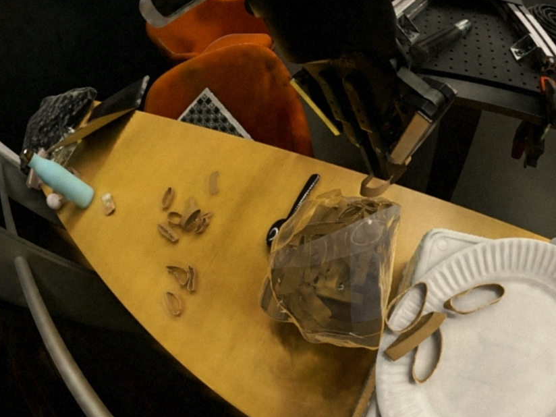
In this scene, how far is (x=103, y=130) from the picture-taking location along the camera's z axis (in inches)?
35.86

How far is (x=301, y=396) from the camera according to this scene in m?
0.371

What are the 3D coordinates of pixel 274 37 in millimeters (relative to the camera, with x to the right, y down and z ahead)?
(-3, -90, 135)

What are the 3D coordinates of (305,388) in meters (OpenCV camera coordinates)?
(0.036, 0.269, 0.375)

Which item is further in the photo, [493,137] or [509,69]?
[493,137]

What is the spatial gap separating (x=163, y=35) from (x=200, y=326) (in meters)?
1.472

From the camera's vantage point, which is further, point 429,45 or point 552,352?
point 429,45

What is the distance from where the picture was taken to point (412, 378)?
0.206m

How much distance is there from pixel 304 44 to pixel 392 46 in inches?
1.82

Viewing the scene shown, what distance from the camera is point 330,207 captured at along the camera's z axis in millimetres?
357

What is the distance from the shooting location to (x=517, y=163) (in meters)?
1.041

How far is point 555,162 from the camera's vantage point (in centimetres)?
95.4

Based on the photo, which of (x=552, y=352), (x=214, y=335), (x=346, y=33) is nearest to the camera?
(x=346, y=33)

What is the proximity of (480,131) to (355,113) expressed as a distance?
143.9 centimetres

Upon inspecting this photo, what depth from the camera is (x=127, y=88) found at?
38.34 inches

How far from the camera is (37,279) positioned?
1.842 ft

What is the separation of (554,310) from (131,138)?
0.995 m
